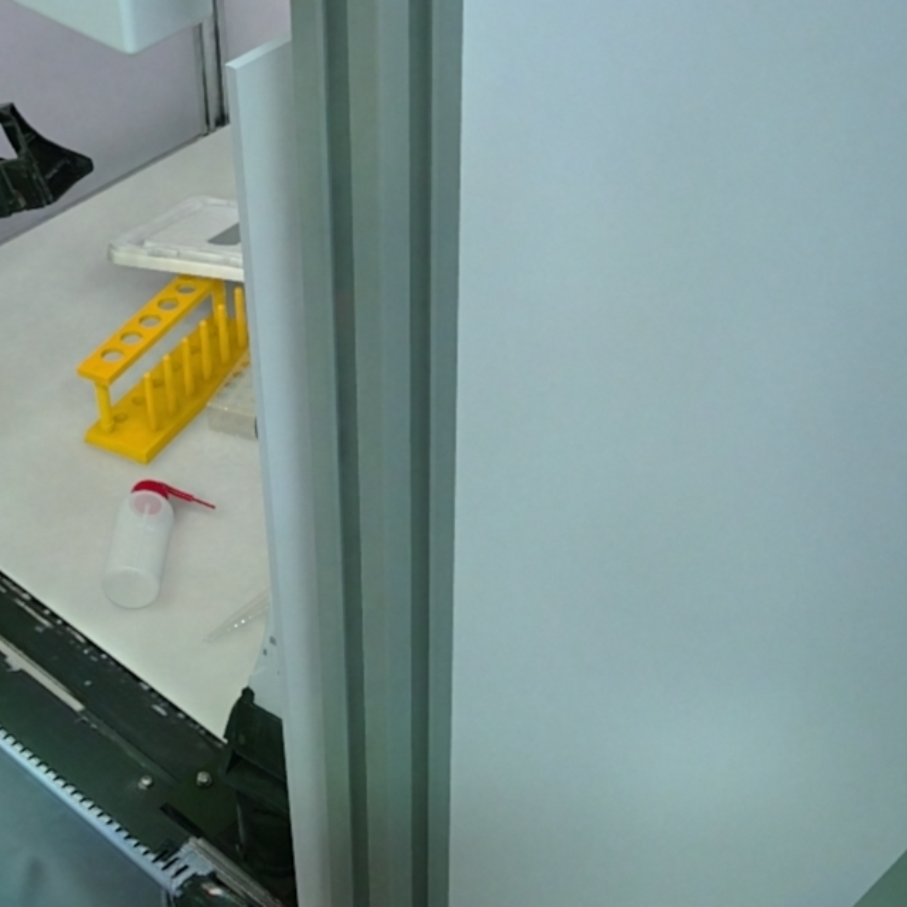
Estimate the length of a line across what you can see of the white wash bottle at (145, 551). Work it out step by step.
Real size ~ 5.3 cm
Edges: (109, 543), (166, 556)
Size in the image = sqrt((166 - 109)**2 + (556 - 543)**2) = 58 px
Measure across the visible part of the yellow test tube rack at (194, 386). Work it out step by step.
Real size ~ 22.8 cm
Edges: (85, 443), (240, 287)
Size in the image = sqrt((240 - 85)**2 + (443 - 287)**2) = 220 px
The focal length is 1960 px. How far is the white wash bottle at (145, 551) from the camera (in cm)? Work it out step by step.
Distance from the camera = focal length * real size / size in the image = 1960 * 5.3 / 58 = 179.1 cm
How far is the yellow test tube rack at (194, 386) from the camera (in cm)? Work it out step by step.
Distance from the camera = focal length * real size / size in the image = 1960 * 22.8 / 220 = 203.1 cm
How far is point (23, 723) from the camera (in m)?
1.665
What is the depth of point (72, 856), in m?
1.550
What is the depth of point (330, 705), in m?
0.818
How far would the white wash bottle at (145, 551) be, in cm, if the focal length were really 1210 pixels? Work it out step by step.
Distance from the camera = focal length * real size / size in the image = 1210 * 5.3 / 58 = 110.6 cm
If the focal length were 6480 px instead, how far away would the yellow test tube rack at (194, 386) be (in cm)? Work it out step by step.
Distance from the camera = focal length * real size / size in the image = 6480 * 22.8 / 220 = 671.6 cm
